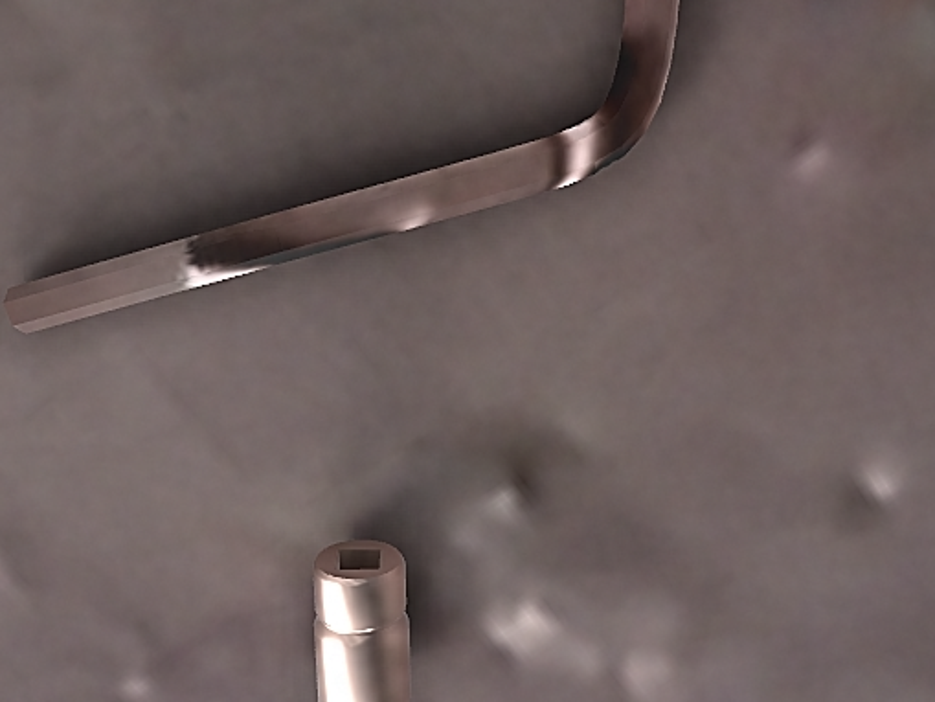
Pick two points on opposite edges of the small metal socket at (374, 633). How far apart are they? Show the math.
Actual size ≈ 1.5 cm
Edge pixels: (314, 635), (409, 632)
Size in pixels = sqrt((409 - 314)^2 + (635 - 632)^2) = 95 px
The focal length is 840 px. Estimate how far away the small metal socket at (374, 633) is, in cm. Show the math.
Distance = focal length * actual size / size in pixels = 840 * 1.5 / 95 = 13.3 cm
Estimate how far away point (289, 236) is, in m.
0.12
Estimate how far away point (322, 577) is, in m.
0.12
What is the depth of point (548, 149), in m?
0.11
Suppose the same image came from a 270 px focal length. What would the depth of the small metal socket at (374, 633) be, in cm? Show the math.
Distance = focal length * actual size / size in pixels = 270 * 1.5 / 95 = 4.3 cm
